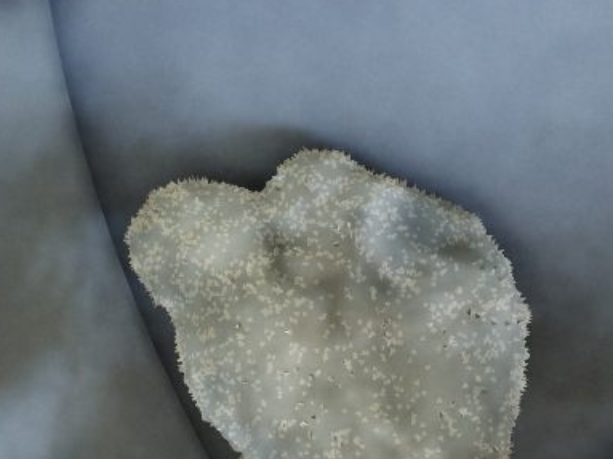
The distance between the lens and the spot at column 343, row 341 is 3.9 inches.
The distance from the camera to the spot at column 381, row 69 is 4.7 inches.
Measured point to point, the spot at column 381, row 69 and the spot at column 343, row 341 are 2.8 inches apart.
